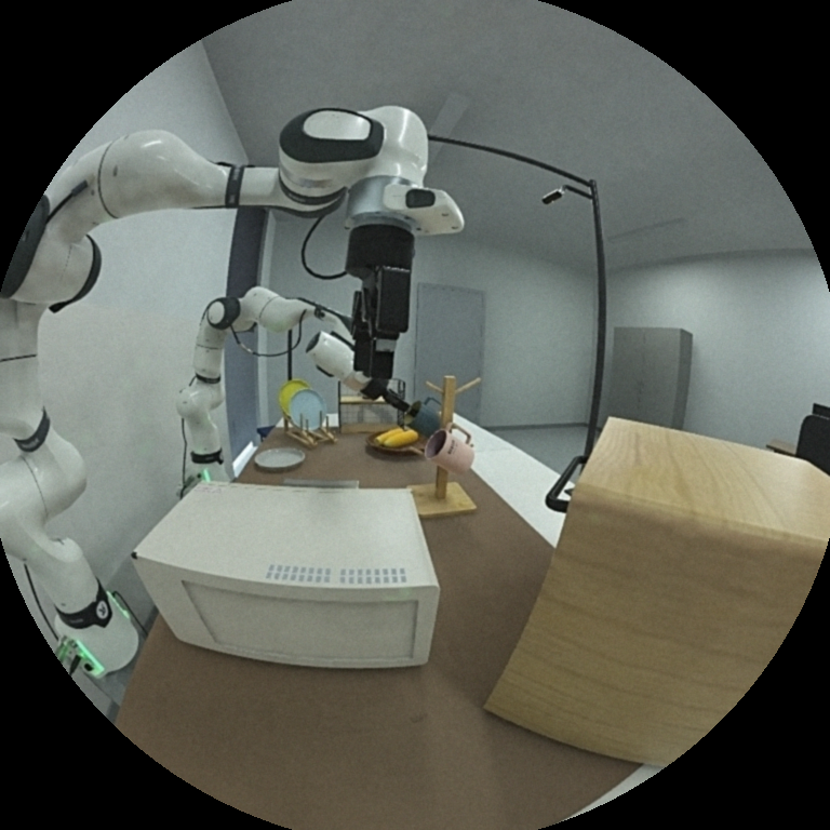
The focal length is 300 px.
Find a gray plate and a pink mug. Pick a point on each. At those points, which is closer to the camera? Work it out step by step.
Gray plate: at (282, 459), depth ~ 99.6 cm
Pink mug: at (457, 451), depth ~ 67.1 cm
Compare the depths: 67.1 < 99.6
Closer to the camera: pink mug
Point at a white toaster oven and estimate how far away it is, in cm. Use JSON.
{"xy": [260, 574], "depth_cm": 23.9}
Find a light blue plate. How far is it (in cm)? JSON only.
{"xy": [316, 402], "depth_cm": 129.2}
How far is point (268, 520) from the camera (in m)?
0.33
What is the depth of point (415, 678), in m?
0.29
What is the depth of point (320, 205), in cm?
31.3
